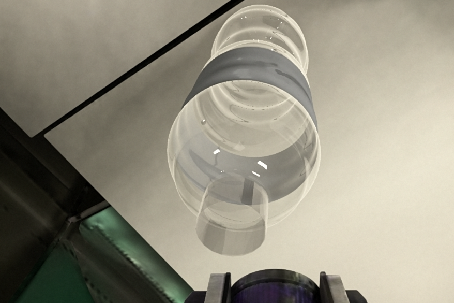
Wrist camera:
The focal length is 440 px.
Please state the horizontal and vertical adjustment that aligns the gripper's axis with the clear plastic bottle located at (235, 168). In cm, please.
Left: 1.5 centimetres, up: 3.5 centimetres

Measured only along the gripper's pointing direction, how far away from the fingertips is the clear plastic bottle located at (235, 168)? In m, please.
0.038 metres

